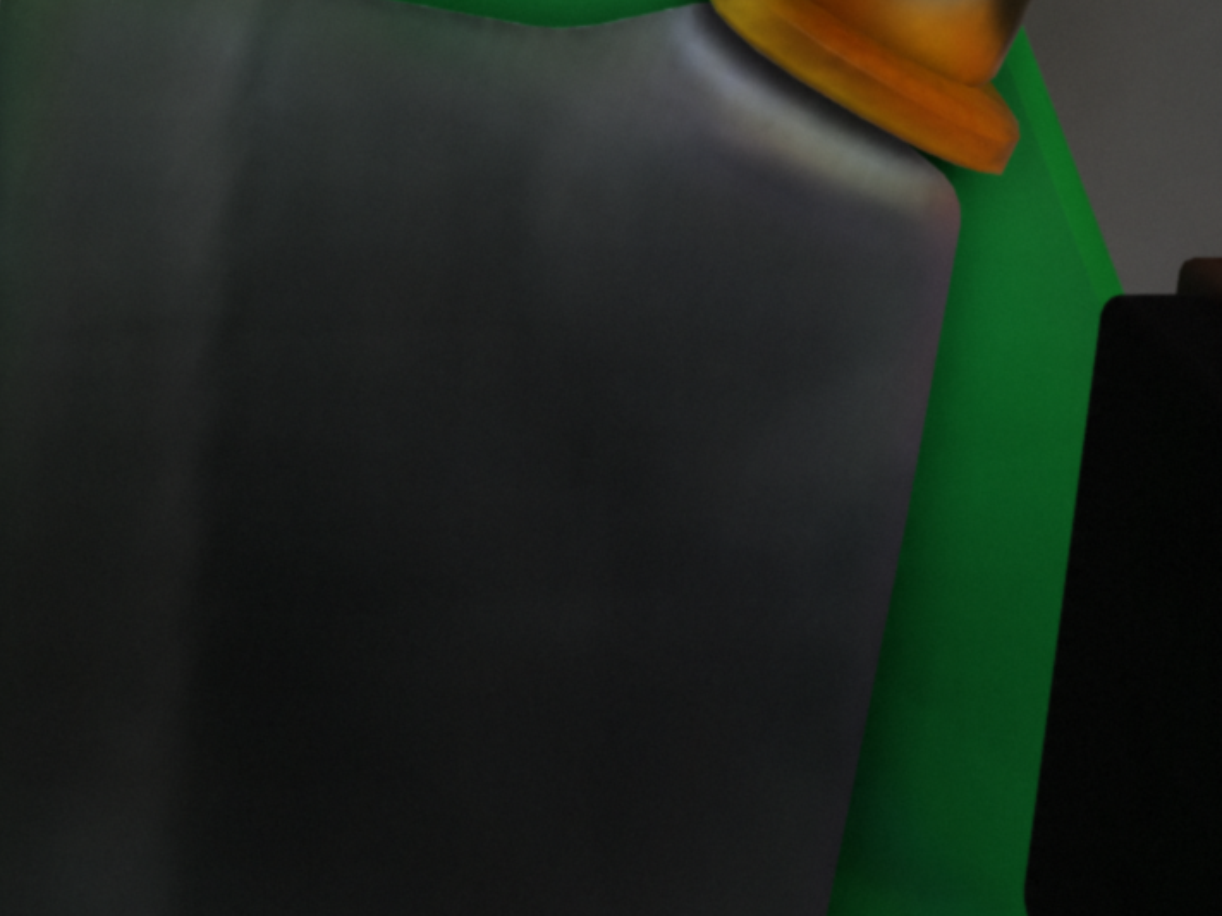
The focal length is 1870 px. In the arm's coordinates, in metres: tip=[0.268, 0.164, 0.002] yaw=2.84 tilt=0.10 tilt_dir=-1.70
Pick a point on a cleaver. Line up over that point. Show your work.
Cleaver: pixel (310, 511)
Where the gripper would land: (404, 163)
Error right in the picture ≈ -0.009 m
Error up in the picture ≈ -0.033 m
Picture right, in the arm's axes = (cos(yaw), sin(yaw)) = (cos(2.84), sin(2.84)) = (-0.955, 0.297)
Picture up, in the arm's axes = (-sin(yaw), cos(yaw)) = (-0.297, -0.955)
Move = error right * picture right + error up * picture up = -0.009 * (-0.955, 0.297) + (-0.033) * (-0.297, -0.955) = (0.018, 0.029) m
Target = tip + move = (0.268, 0.164) + (0.018, 0.029) = (0.286, 0.193) m
Distance to move = sqrt(0.018^2 + 0.029^2) = 0.034 m
Already lined up (within 0.02 m)? 0.034 >= 0.02, so no
